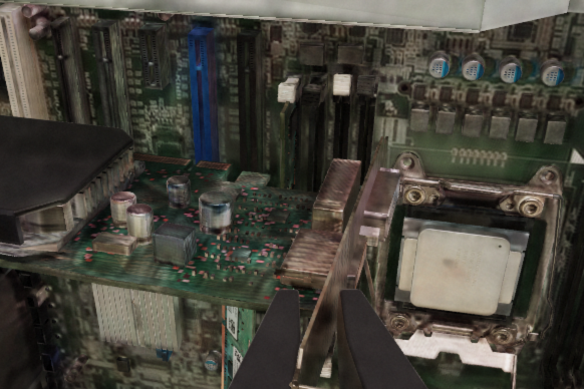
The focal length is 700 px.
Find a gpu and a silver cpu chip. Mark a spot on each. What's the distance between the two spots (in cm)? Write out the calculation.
Gpu: at (251, 247), depth ≈ 17.2 cm
Silver cpu chip: at (435, 270), depth ≈ 30.8 cm
Gap across the image ≈ 7.7 cm
Depth gap = 30.8 - 17.2 = 13.6 cm
Total distance = √(gap across the image² + depth gap²) = √(7.7² + 13.6²) = 15.6 cm
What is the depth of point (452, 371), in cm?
35.0
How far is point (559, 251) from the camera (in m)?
0.303
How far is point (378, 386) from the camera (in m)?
0.110
